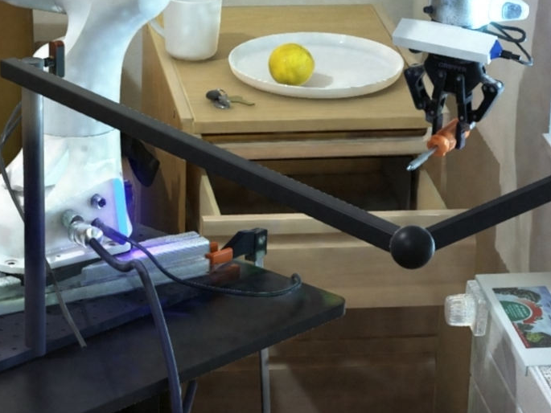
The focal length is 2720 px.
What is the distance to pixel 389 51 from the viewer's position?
4180 millimetres

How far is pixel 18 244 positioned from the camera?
3.211 m

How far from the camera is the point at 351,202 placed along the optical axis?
161.84 inches

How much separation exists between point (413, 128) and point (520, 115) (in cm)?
15.9

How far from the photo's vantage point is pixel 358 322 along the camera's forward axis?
13.286 ft

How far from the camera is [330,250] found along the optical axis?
12.351 feet

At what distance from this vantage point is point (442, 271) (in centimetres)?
380.1

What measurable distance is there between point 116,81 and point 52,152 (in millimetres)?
113

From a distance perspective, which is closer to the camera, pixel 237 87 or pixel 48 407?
pixel 48 407

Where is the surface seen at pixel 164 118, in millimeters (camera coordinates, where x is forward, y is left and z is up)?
(4133, 168, 134)

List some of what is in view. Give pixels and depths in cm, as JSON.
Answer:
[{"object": "yellow lemon", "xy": [281, 69], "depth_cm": 401.3}, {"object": "black cord", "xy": [244, 294], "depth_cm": 323.2}, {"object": "white mug", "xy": [196, 22], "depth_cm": 412.8}, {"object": "orange screwdriver", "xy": [433, 146], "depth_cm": 359.3}]

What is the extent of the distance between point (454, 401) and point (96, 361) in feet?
4.600

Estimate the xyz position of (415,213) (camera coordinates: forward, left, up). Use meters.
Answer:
(3.771, -0.194, -0.009)

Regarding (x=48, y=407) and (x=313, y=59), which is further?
(x=313, y=59)

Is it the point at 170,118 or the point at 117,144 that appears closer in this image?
the point at 117,144

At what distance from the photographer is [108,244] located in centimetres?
327.4

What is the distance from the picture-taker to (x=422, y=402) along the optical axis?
4.112 metres

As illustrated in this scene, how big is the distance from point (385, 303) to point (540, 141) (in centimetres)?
31.6
